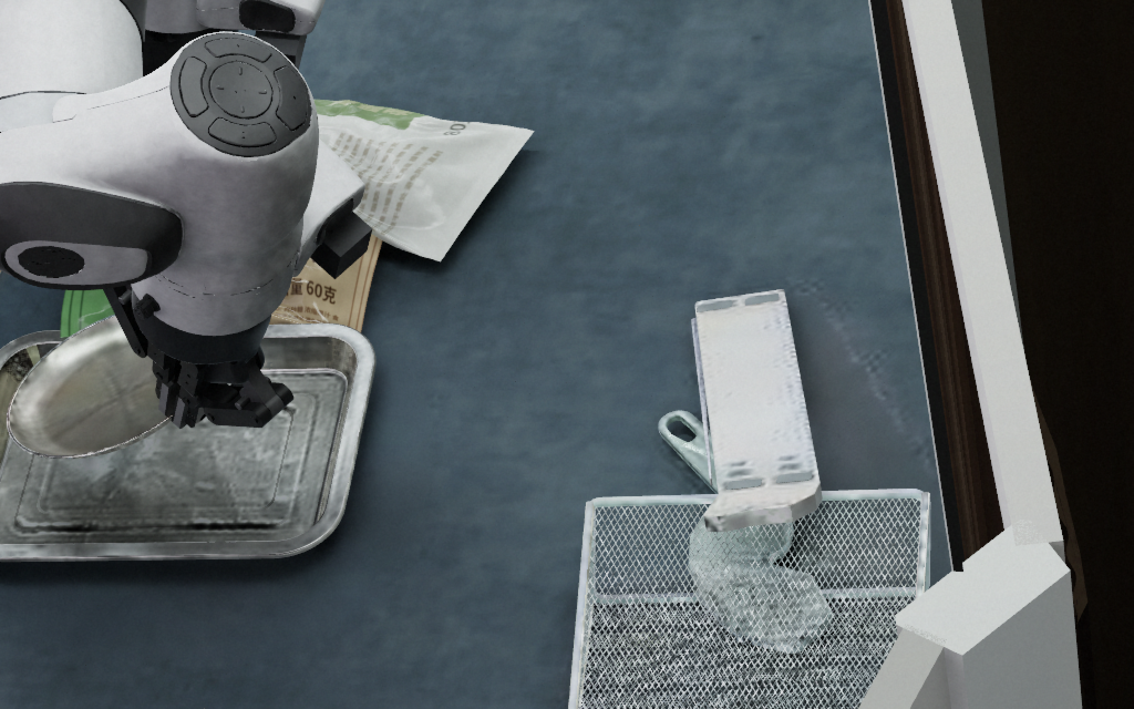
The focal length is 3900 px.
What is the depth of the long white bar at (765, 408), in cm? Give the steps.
Real span ≈ 6.1 cm
Endpoints: (702, 417), (805, 403)
Span in the image = sqrt((805 - 702)^2 + (417 - 403)^2) = 104 px
Distance = focal length * real span / span in the image = 3900 * 6.1 / 104 = 228.8 cm
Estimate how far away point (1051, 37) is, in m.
1.559
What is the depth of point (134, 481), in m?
2.292
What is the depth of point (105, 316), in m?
2.353
